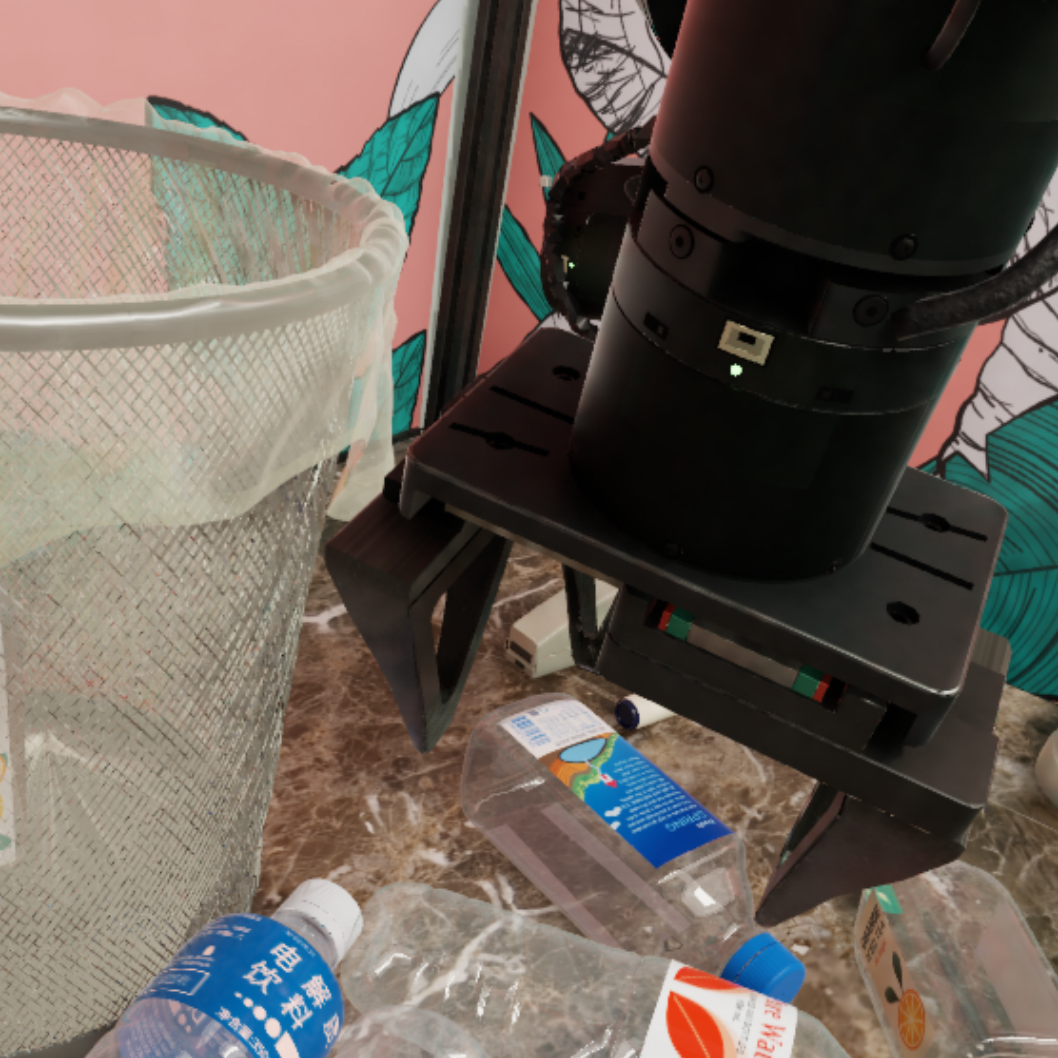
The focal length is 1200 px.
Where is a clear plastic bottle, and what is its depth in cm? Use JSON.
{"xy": [661, 895], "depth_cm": 47.3}
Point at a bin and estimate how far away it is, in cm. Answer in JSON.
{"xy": [271, 703], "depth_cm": 41.2}
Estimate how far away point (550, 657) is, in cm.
69.1
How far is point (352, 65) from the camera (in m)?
0.833
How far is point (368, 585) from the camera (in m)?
0.233
